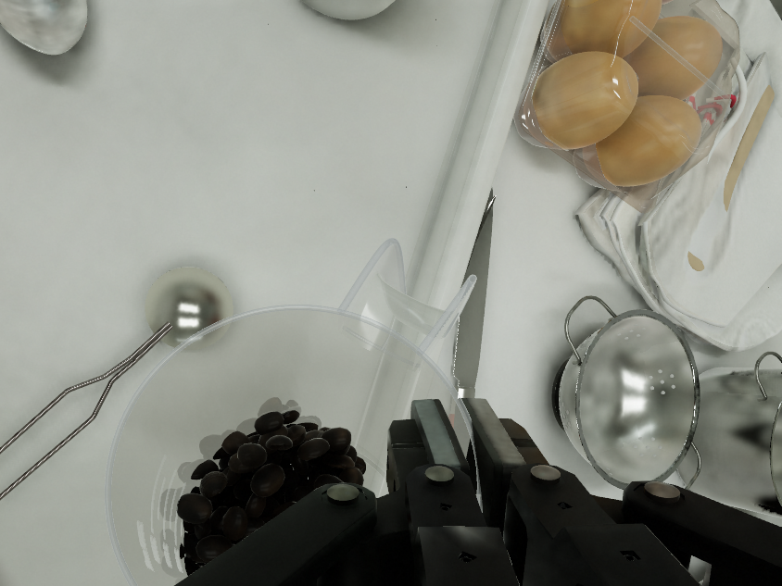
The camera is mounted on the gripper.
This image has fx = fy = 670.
> Is the fingertip distance to the small steel colander located at 648,414 shorter than 60 cm? Return JSON.
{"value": true}
> So if I just push forward from here, do I pass within 4 cm of the small steel ladle? Return JSON.
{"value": false}
> What forward advance puts the fingertips level with the small steel ladle in cm? Return JSON.
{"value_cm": 13.5}
